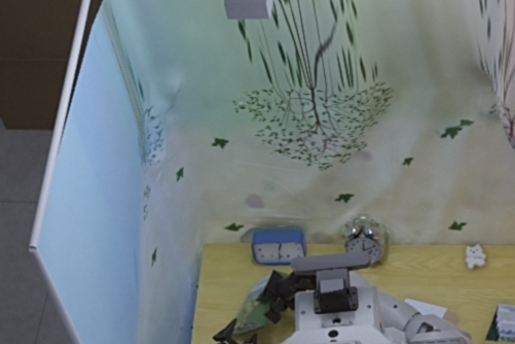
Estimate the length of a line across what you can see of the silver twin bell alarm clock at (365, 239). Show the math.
Actual span ≈ 11.7 cm
Opposite edges: (342, 235), (384, 243)
Span in pixels = √((384 − 342)² + (243 − 235)²) = 43 px
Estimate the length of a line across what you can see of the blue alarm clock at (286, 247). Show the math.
Actual span ≈ 15.5 cm
Opposite edges: (250, 247), (307, 247)
Span in pixels = 307 − 250 = 57 px
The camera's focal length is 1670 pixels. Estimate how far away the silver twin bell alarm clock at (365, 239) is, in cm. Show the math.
Distance = focal length × actual span ÷ span in pixels = 1670 × 11.7 ÷ 43 = 454.4 cm
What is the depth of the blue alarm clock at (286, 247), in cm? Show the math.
Distance = focal length × actual span ÷ span in pixels = 1670 × 15.5 ÷ 57 = 454.1 cm
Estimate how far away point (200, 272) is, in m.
4.67
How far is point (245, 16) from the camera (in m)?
3.10
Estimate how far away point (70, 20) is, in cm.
552.6
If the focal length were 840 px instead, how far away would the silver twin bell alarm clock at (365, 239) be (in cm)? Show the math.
Distance = focal length × actual span ÷ span in pixels = 840 × 11.7 ÷ 43 = 228.6 cm
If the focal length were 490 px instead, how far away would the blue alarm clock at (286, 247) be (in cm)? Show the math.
Distance = focal length × actual span ÷ span in pixels = 490 × 15.5 ÷ 57 = 133.2 cm
